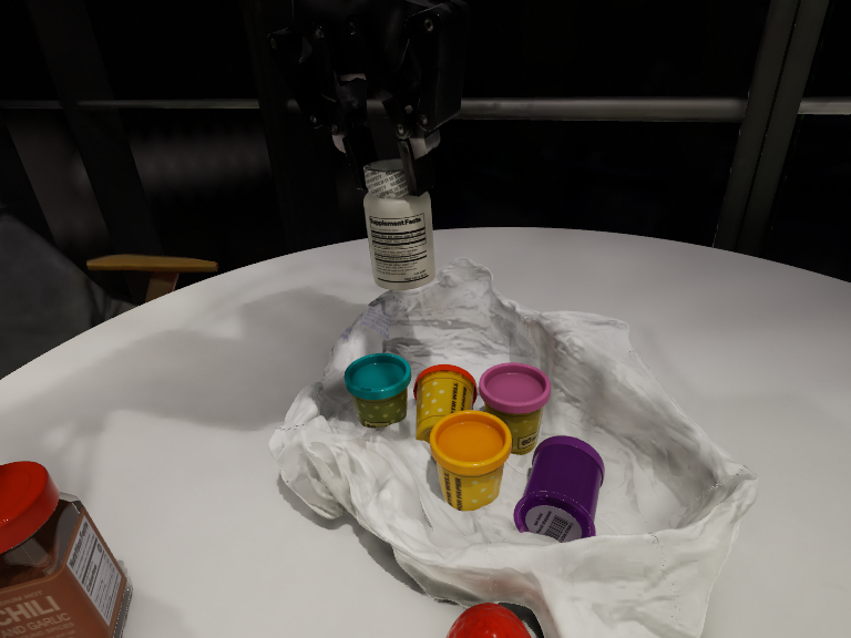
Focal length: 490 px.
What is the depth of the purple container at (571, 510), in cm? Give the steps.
Actual size ≈ 5.5 cm
Opposite edges: (551, 537), (573, 447)
Apparent size = √((573 − 551)² + (537 − 447)²) = 93 px
Depth = focal length × actual size ÷ apparent size = 490 × 5.5 ÷ 93 = 29.0 cm
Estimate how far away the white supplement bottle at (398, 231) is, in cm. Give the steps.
Actual size ≈ 6.5 cm
Opposite edges: (396, 197), (403, 290)
Apparent size = √((403 − 396)² + (290 − 197)²) = 93 px
Depth = focal length × actual size ÷ apparent size = 490 × 6.5 ÷ 93 = 34.2 cm
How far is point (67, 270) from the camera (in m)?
1.34
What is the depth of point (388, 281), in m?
0.35
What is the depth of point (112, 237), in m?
1.90
